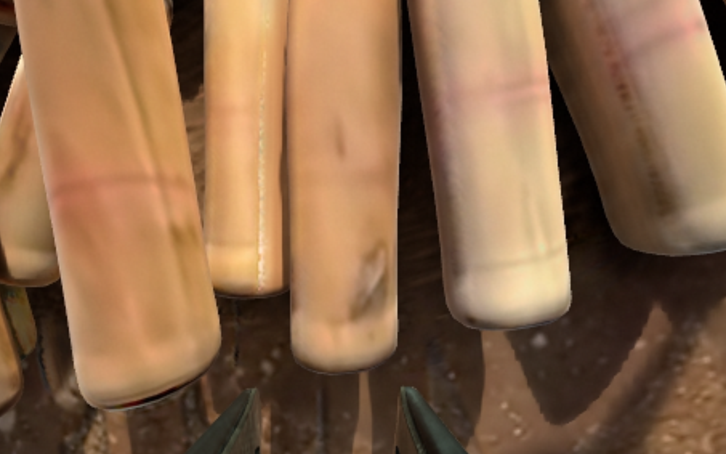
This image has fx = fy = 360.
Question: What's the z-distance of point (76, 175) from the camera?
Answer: 66 mm.

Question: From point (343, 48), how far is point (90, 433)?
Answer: 182 mm

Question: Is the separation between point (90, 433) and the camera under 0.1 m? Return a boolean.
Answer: False

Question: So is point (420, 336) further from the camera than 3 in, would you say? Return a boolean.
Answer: True

